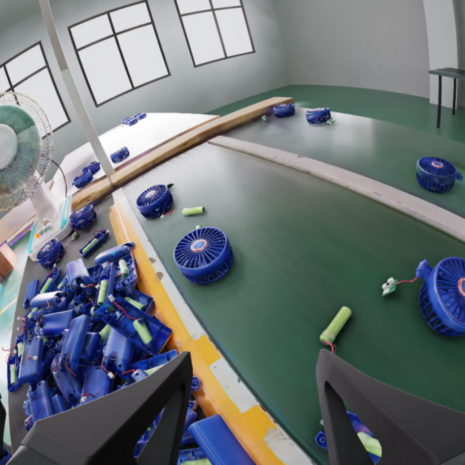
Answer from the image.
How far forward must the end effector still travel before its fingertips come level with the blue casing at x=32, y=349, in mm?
115 mm

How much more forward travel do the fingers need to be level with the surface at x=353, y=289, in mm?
187 mm

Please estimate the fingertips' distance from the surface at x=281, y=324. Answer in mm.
195 mm

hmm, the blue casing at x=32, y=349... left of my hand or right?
Left

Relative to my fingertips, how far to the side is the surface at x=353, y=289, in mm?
Right: 128 mm

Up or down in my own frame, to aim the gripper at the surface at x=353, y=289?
Down

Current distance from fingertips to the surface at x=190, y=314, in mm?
234 mm

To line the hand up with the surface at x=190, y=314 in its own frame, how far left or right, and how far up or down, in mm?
Left: 83 mm; down: 100 mm

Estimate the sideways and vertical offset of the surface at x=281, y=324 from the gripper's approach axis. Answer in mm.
Right: 34 mm; down: 95 mm

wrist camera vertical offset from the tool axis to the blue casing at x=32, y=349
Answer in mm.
Down: 156 mm

